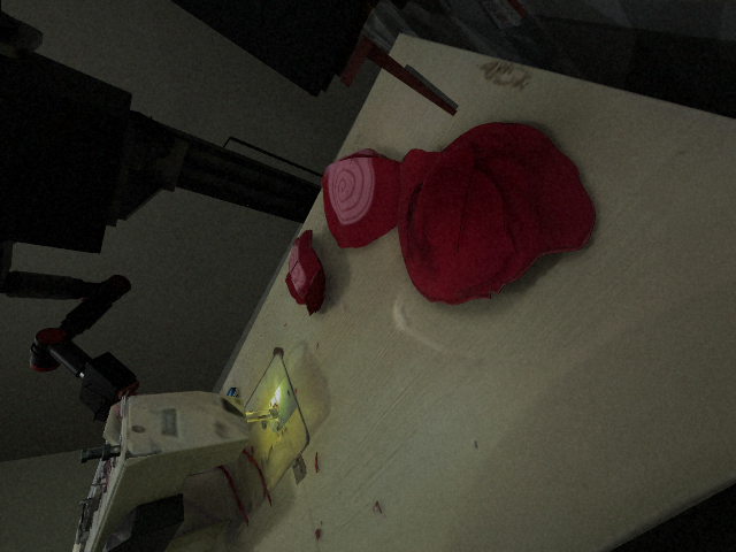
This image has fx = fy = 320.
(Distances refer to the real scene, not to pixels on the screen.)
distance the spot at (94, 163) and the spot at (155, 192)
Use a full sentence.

The straight-line distance between the spot at (94, 163) and the spot at (155, 192) is 8.6 inches.

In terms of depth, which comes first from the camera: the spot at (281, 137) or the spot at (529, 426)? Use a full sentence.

The nearer to the camera, of the spot at (281, 137) and the spot at (529, 426), is the spot at (529, 426).

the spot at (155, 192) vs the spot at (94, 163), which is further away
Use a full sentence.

Of the two, the spot at (155, 192) and the spot at (94, 163), the farther is the spot at (155, 192).

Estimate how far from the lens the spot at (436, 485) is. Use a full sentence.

From the viewpoint of this photo, the spot at (436, 485) is 12.2 inches away.

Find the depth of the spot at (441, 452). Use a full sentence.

The spot at (441, 452) has a depth from the camera of 12.3 inches.

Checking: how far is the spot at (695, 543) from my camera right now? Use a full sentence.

The camera is separated from the spot at (695, 543) by 10.4 inches.

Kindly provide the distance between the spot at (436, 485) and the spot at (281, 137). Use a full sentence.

The actual distance between the spot at (436, 485) and the spot at (281, 137) is close to 73.7 inches.

